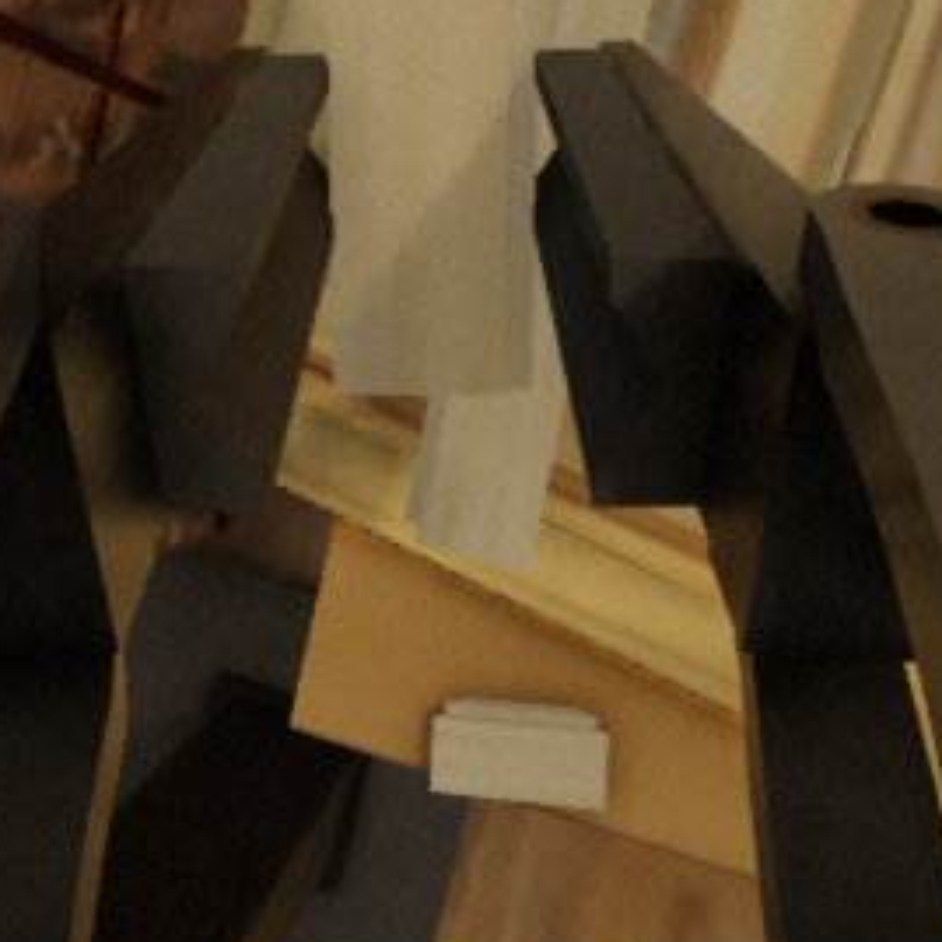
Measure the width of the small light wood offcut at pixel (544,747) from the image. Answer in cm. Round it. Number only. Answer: 3
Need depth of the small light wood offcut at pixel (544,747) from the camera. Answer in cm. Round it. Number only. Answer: 27
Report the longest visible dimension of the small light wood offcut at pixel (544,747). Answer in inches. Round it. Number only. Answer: 2
